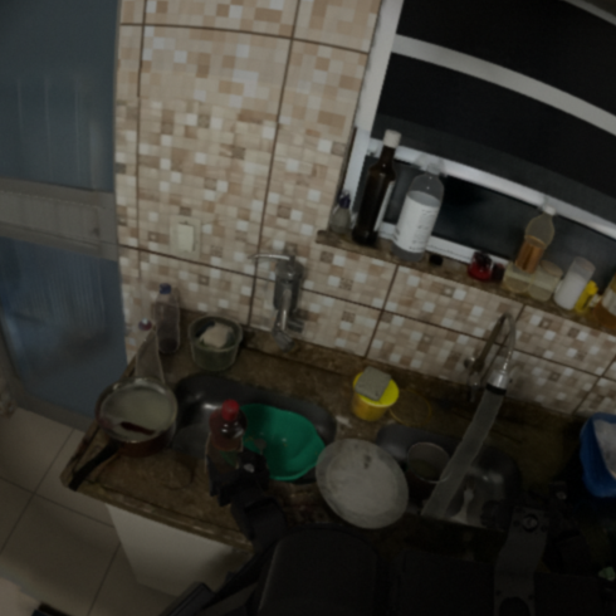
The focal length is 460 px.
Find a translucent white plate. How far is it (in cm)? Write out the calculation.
Location: (353, 488)
Edges: (326, 447), (398, 519)
Span in the image = √((398 - 326)² + (519 - 447)²) = 102 px
Real span ≈ 22.5 cm
Depth = focal length · real span / span in the image = 460 · 22.5 / 102 = 101.5 cm
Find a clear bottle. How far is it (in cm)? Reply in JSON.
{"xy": [164, 330], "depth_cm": 113.4}
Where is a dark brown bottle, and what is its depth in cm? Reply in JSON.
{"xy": [361, 230], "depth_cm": 99.5}
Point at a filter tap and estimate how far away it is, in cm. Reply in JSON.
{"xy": [288, 278], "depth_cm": 102.5}
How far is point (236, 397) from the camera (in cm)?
122.5
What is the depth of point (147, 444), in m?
0.92
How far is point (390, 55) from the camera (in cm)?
79.6
